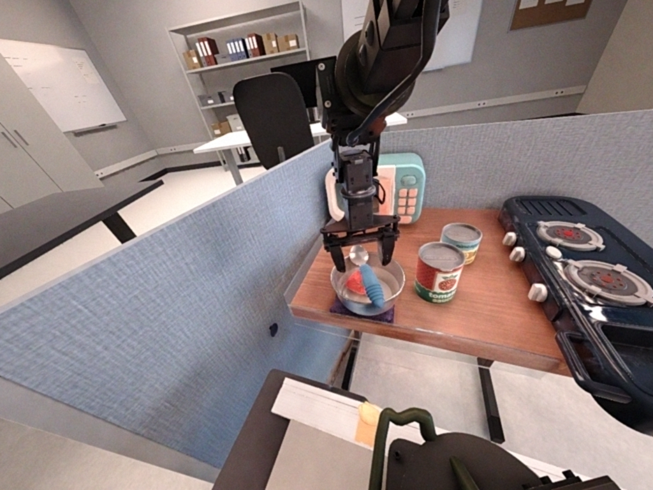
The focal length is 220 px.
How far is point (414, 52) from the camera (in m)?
0.101
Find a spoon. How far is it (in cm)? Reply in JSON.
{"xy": [356, 252], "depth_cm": 39.6}
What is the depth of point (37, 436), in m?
0.934
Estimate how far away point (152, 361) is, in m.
0.313
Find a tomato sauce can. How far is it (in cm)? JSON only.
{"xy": [437, 282], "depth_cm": 33.3}
